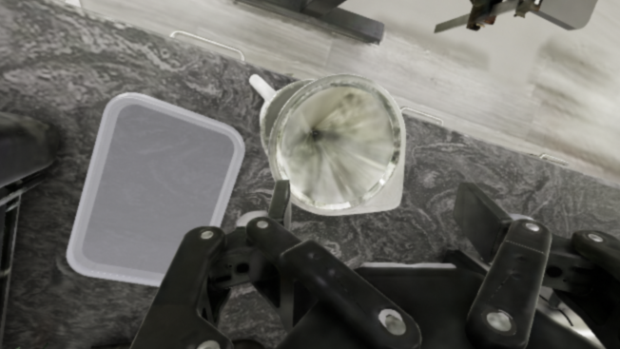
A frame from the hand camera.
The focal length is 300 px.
At what distance from the camera does the cone-shaped coffee filter at column 332, row 144 appear? 29.0 cm
What's the distance between the translucent plastic lid at column 164, row 193 and the coffee dripper stand at column 273, row 104? 18.7 cm
Distance from the metal handle at column 238, row 50 to the point at column 404, row 185? 32.7 cm
Depth estimate for the coffee dripper stand at column 273, row 104, please. 28.6 cm
camera to the metal handle at column 238, row 50 distance pls 46.3 cm
Please tell me whether the translucent plastic lid at column 164, row 193 or the point at column 496, row 27 is farther from the camera. The point at column 496, row 27
I need to know which is nearer the camera, the point at column 378, row 88 or the point at column 236, row 179. The point at column 378, row 88
how far between the cone-shaped coffee filter at column 332, row 144 and the point at column 562, row 44 189.2 cm
